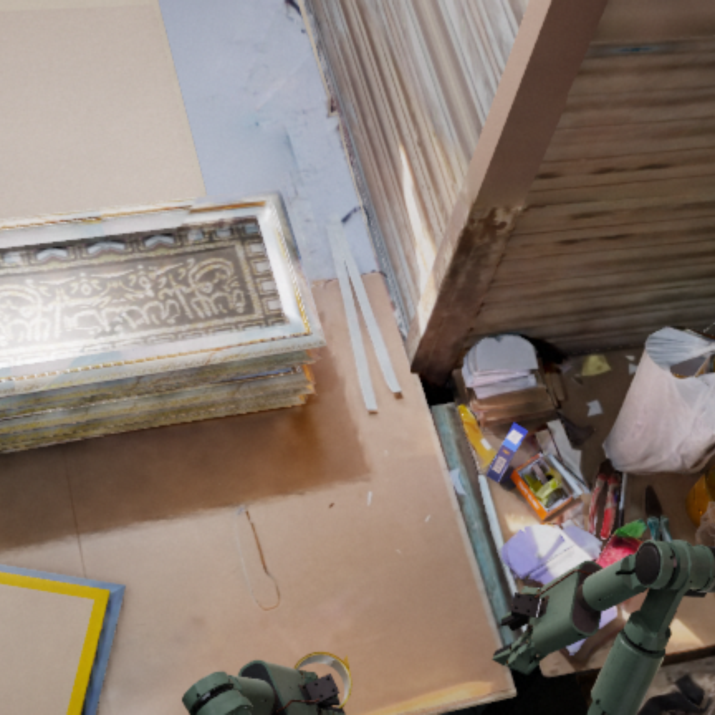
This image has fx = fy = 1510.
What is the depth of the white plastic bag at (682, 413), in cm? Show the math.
Real span ≈ 23.7 cm
Endpoints: (658, 473), (714, 336)
Apparent span = √((714 - 658)² + (473 - 336)²) = 148 px
Distance from the camera = focal length × real span / apparent span = 1510 × 23.7 / 148 = 241.8 cm
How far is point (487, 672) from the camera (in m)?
2.175
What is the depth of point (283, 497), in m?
2.235
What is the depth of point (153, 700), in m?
2.034
